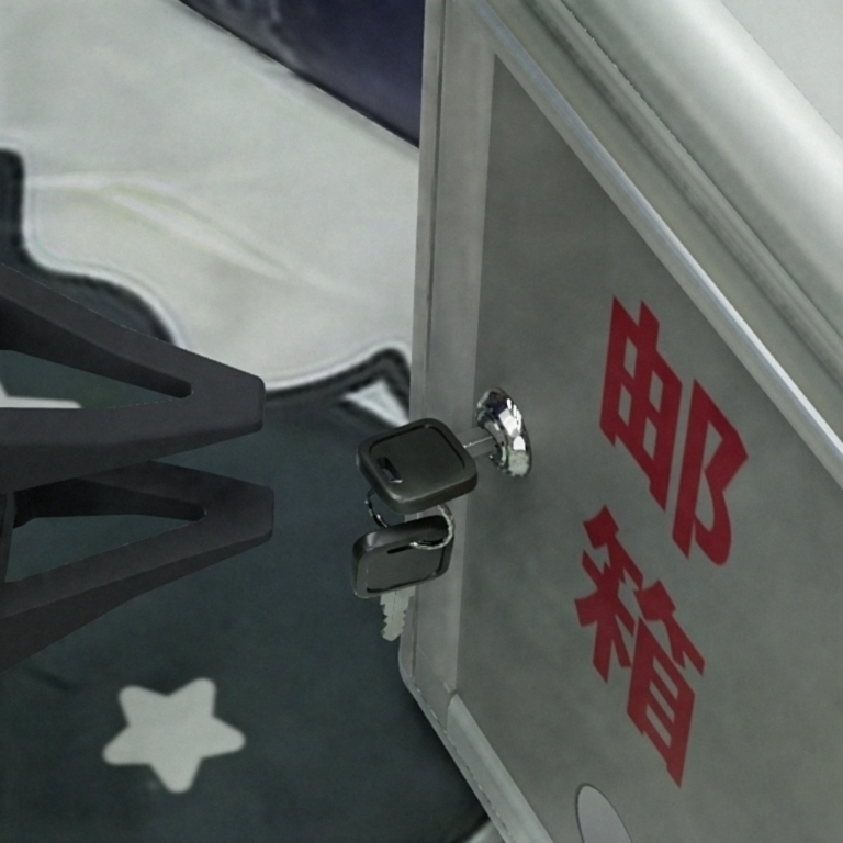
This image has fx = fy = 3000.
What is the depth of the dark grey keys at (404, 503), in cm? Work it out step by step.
Physical size ≈ 4.3 cm
Edges: (365, 598), (439, 420)
Apparent size = √((439 - 365)² + (598 - 420)²) = 193 px
Distance from the camera = focal length × physical size / apparent size = 3000 × 4.3 / 193 = 66.8 cm
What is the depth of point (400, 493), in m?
0.63
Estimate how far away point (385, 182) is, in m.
0.90
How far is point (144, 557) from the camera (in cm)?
64.4
